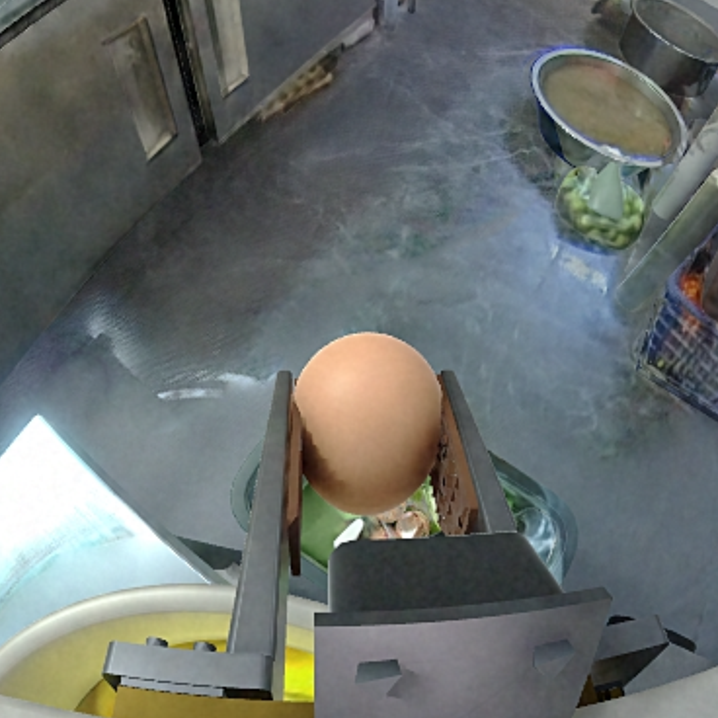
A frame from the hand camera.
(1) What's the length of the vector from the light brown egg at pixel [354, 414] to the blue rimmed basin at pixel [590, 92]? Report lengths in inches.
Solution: 64.3 inches
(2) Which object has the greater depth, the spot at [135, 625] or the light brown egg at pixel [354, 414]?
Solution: The spot at [135, 625]
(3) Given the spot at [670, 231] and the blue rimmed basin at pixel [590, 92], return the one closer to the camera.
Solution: The spot at [670, 231]
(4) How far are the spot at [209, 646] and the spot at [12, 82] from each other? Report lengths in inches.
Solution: 32.9 inches
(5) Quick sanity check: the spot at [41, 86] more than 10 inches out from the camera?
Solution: Yes
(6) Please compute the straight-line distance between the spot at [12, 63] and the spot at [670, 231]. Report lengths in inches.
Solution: 49.1 inches
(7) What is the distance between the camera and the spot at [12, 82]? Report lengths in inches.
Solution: 23.5 inches
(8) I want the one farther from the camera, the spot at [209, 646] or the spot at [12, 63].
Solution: The spot at [12, 63]
